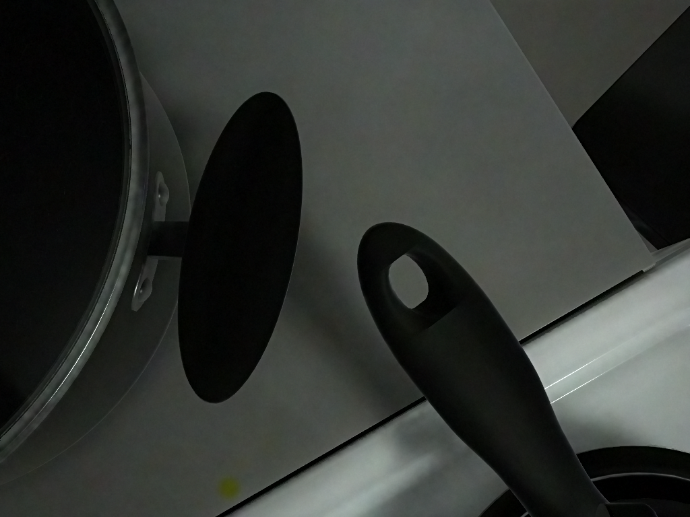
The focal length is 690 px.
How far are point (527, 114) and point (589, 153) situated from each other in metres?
0.199

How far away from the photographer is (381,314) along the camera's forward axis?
199 millimetres

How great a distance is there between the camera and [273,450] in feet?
0.983

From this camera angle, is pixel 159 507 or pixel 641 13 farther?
pixel 641 13

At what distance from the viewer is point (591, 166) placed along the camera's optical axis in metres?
0.323

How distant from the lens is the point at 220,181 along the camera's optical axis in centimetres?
21.2

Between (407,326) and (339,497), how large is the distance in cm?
13.0

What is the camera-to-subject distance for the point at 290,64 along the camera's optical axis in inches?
12.96

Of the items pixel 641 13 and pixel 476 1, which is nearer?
pixel 476 1

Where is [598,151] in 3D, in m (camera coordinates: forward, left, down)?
(0.504, -0.184, -0.078)

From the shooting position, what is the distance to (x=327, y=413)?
0.993 ft

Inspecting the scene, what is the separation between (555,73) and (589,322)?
110.7 cm

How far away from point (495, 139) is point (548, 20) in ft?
3.695

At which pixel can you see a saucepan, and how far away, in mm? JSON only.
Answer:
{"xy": [542, 475], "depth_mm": 210}

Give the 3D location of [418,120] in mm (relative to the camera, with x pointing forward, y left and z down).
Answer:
(325, -34, -65)

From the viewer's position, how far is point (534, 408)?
0.207m

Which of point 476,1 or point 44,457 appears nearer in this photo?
point 44,457

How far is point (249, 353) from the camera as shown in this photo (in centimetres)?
20.1
